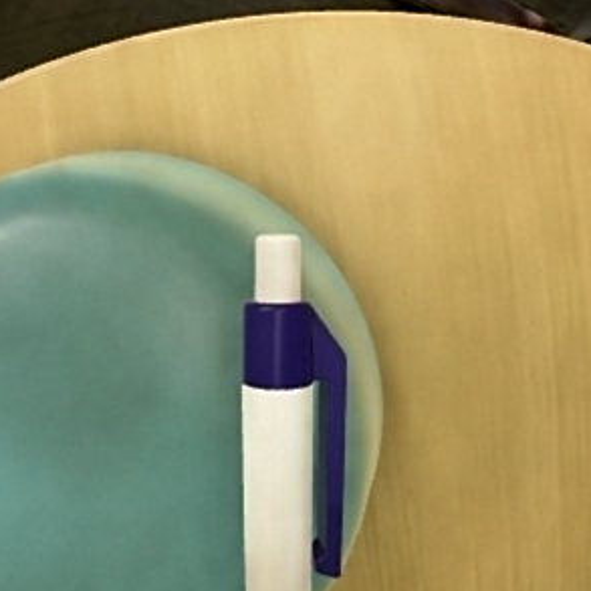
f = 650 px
In this image, which is closer: the spot at <1, 109> or the white pen seen at <279, 376>?
(A) the white pen seen at <279, 376>
(B) the spot at <1, 109>
A

Looking at this photo, what's the depth of the spot at <353, 372>?
(A) 298 mm
(B) 83 mm
(C) 157 mm
(D) 566 mm
C

Depth reading at the spot at <164, 416>?
(A) 134 mm
(B) 239 mm
A

How much distance separates the camera from the spot at <557, 333>?
(A) 53 mm
(B) 103 mm
(C) 203 mm
C

Camera-to-spot at <168, 364> range?
(A) 200 mm
(B) 450 mm
(C) 133 mm
(D) 300 mm
C

Say the depth of the spot at <501, 138>.
(A) 391 mm
(B) 99 mm
(C) 196 mm
C

